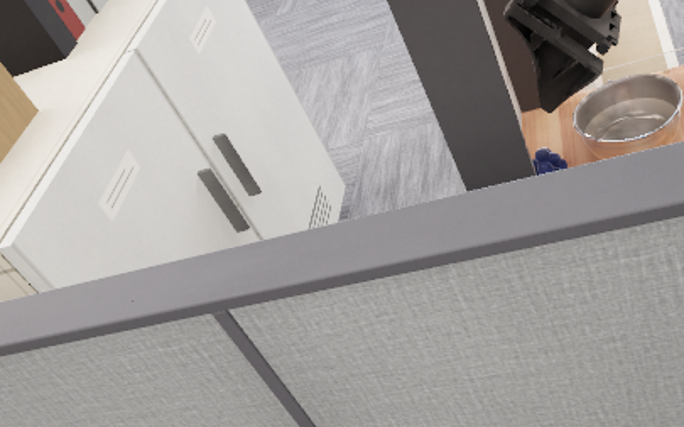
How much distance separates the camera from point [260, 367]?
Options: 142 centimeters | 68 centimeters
68 centimeters
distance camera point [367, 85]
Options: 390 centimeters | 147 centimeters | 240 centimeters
240 centimeters
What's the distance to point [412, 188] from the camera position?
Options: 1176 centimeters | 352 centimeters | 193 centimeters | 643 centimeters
193 centimeters
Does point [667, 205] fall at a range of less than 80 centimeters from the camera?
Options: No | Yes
Yes
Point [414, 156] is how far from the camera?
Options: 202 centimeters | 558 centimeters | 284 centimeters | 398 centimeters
202 centimeters
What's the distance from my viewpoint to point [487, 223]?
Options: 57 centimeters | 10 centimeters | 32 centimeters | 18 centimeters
57 centimeters
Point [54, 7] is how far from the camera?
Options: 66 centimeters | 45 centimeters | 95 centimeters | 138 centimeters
138 centimeters
